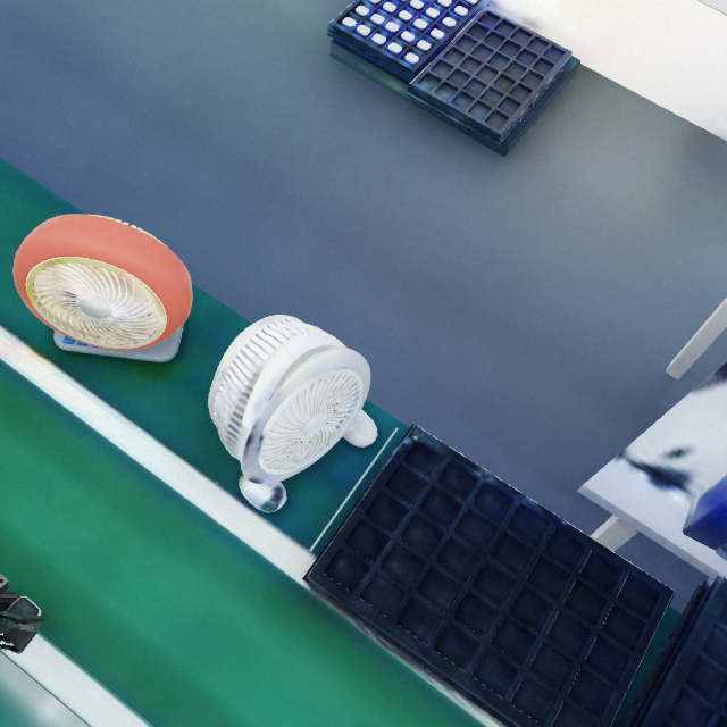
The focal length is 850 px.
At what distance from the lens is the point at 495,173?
257.1 centimetres

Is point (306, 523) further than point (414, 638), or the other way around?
point (306, 523)

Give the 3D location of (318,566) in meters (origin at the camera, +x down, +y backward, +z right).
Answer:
(0.278, -1.162, -0.061)

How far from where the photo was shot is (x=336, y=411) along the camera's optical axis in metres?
1.18

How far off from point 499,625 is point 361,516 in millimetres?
238

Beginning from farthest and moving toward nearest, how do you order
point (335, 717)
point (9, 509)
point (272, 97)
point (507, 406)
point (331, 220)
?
point (272, 97) > point (331, 220) > point (507, 406) > point (9, 509) > point (335, 717)

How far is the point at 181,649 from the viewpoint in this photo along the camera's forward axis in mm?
1145

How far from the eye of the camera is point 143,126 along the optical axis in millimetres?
2535

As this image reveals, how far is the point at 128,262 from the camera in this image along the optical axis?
45.06 inches

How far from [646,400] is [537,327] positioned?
13.55 inches

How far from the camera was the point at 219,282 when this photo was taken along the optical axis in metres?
2.30

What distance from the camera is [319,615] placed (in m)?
1.18

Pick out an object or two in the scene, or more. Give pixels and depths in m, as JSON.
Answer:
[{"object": "empty dark tray", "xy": [491, 120], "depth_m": 2.540}, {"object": "coral desk fan", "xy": [56, 274], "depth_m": 1.167}, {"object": "white desk fan", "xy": [299, 399], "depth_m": 1.102}]

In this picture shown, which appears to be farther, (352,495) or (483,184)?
(483,184)

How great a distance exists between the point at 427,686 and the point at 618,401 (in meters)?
1.28

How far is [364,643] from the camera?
1.17 meters

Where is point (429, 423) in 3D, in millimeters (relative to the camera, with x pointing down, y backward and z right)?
(152, -2155, 169)

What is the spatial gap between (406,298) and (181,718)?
142.6 cm
